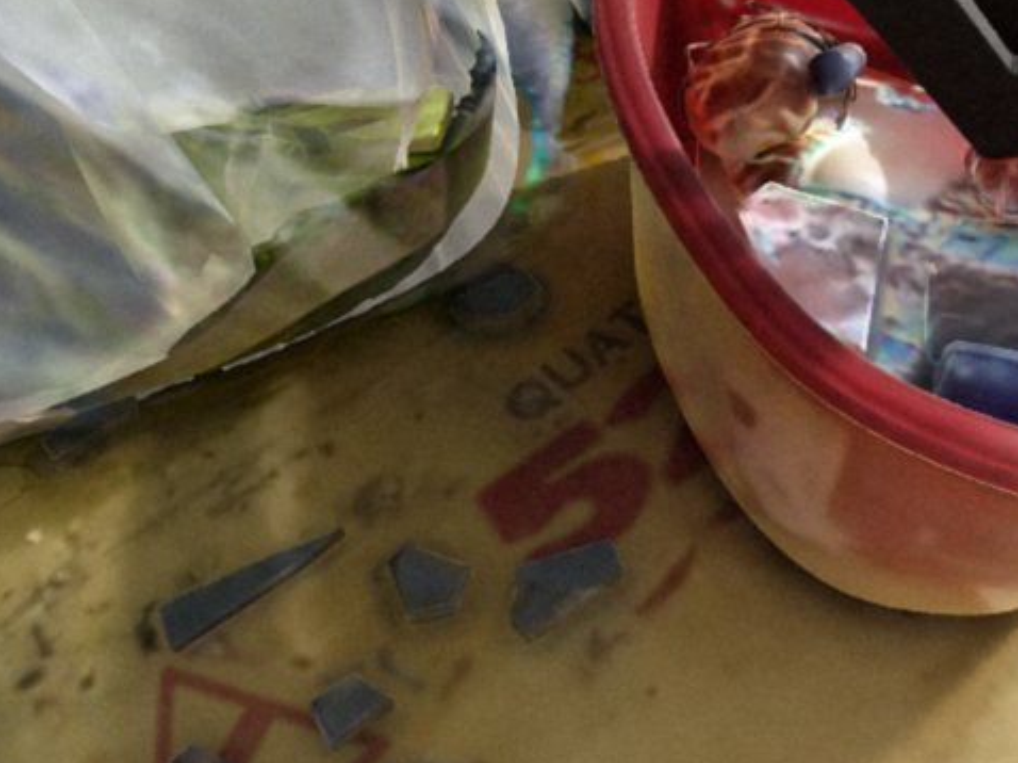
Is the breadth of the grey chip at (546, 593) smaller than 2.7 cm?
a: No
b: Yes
b
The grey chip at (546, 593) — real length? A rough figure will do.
3 cm.
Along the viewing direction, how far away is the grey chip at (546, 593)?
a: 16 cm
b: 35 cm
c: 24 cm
a
